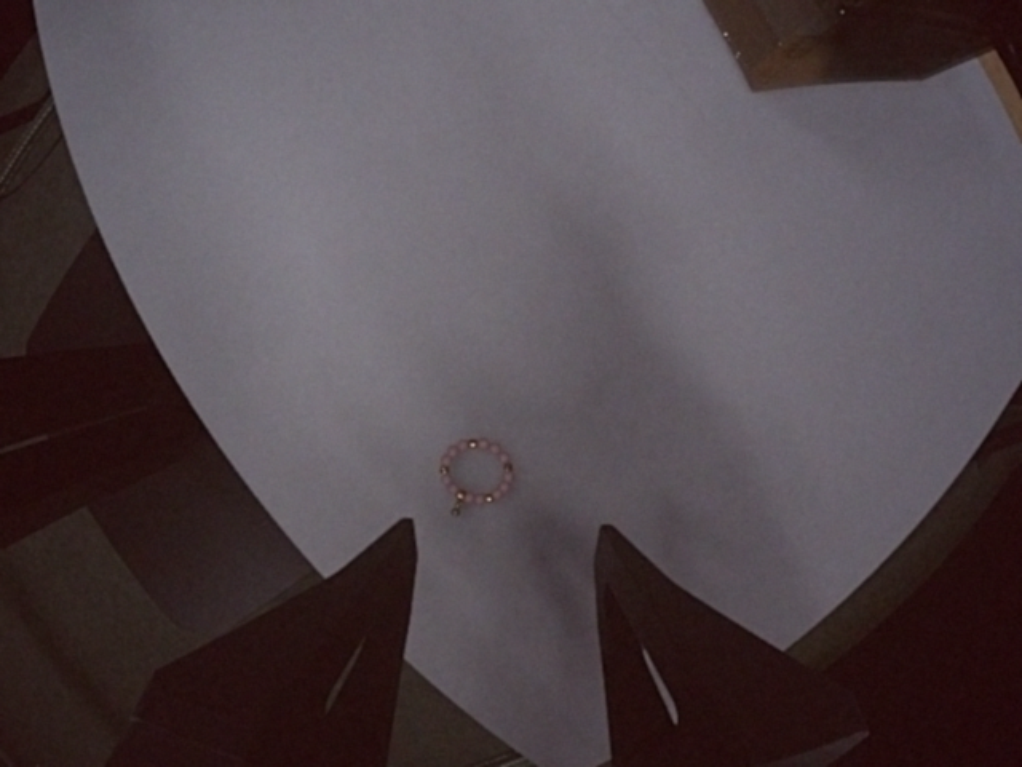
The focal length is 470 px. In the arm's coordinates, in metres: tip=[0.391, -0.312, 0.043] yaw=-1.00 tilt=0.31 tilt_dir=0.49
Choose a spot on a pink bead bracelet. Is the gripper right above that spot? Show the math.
Pink bead bracelet: pixel (457, 491)
Where the gripper would land: (504, 475)
Error right in the picture ~ -0.017 m
Error up in the picture ~ -0.007 m
Picture right, in the arm's axes = (cos(yaw), sin(yaw)) = (cos(-1.00), sin(-1.00)) = (0.540, -0.841)
Picture up, in the arm's axes = (-sin(yaw), cos(yaw)) = (0.841, 0.540)
Move = error right * picture right + error up * picture up = -0.017 * (0.540, -0.841) + (-0.007) * (0.841, 0.540) = (-0.015, 0.011) m
Target = tip + move = (0.391, -0.312) + (-0.015, 0.011) = (0.376, -0.301) m
Distance to move = sqrt((-0.015)**2 + 0.011**2) = 0.019 m
Lined up (within 0.02 m)? 0.019 < 0.02, so yes
